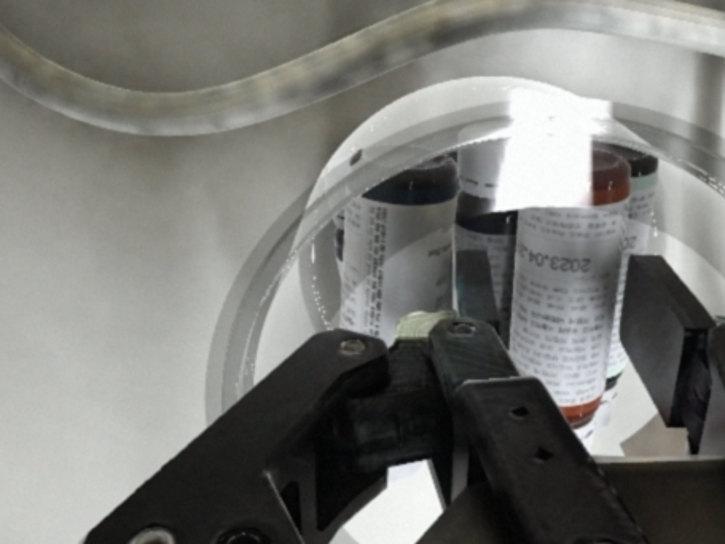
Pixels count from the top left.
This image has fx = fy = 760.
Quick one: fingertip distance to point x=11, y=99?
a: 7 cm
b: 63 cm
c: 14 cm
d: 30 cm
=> c
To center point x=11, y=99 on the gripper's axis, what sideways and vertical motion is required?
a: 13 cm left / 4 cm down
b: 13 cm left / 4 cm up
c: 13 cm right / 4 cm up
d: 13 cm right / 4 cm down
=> b
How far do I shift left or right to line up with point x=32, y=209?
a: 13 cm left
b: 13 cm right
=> a
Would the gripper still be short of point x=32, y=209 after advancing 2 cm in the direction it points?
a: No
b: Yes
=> b
